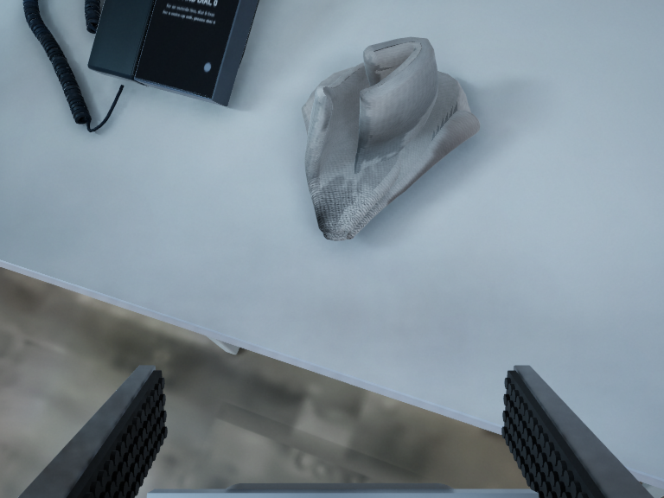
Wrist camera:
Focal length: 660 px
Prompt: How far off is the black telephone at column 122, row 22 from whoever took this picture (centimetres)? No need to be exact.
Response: 49 cm

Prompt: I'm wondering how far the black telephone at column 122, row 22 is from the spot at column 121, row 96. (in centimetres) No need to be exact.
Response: 6 cm

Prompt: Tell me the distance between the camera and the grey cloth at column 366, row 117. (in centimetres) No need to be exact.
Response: 37 cm

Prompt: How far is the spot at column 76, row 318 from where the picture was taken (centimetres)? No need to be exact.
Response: 135 cm

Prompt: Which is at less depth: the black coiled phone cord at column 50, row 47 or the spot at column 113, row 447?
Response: the spot at column 113, row 447

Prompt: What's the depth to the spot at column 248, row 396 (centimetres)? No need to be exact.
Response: 119 cm

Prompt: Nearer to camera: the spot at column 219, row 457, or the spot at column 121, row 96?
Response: the spot at column 121, row 96

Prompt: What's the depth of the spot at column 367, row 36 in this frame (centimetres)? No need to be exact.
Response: 48 cm

